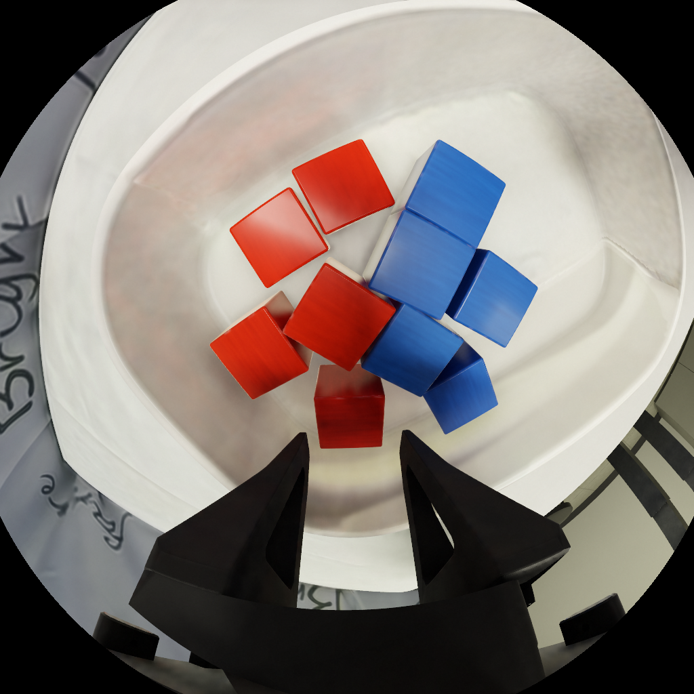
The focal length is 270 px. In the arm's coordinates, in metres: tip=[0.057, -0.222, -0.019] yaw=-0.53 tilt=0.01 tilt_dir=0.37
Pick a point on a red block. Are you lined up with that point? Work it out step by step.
Red block: at (337, 336)
Spot straight below the gripper: (353, 426)
Gap right in the image ≈ -0.006 m
Gap up in the image ≈ 0.044 m
Image right, in the arm's axes = (cos(yaw), sin(yaw)) = (cos(-0.53), sin(-0.53)) = (0.863, -0.506)
Image up, in the arm's axes = (-sin(yaw), cos(yaw)) = (0.506, 0.863)
Move = gap right × image right + gap up × image up = -0.006 × (0.863, -0.506) + 0.044 × (0.506, 0.863) = (0.017, 0.041) m
New position = tip + move = (0.057, -0.222) + (0.017, 0.041) = (0.074, -0.181) m
Length of the move = √(0.017² + 0.041²) = 0.044 m
Lined up (within 0.02 m)? 0.044 ≥ 0.02, so no
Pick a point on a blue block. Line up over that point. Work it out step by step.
Blue block: at (445, 188)
Spot straight below the gripper: (353, 426)
Gap right in the image ≈ 0.033 m
Gap up in the image ≈ 0.099 m
Image right, in the arm's axes = (cos(yaw), sin(yaw)) = (cos(-0.53), sin(-0.53)) = (0.863, -0.506)
Image up, in the arm's axes = (-sin(yaw), cos(yaw)) = (0.506, 0.863)
Move = gap right × image right + gap up × image up = 0.033 × (0.863, -0.506) + 0.099 × (0.506, 0.863) = (0.079, 0.069) m
New position = tip + move = (0.057, -0.222) + (0.079, 0.069) = (0.136, -0.153) m
Length of the move = √(0.079² + 0.069²) = 0.105 m
Lined up before moving (within 0.02 m)? 0.105 ≥ 0.02, so no
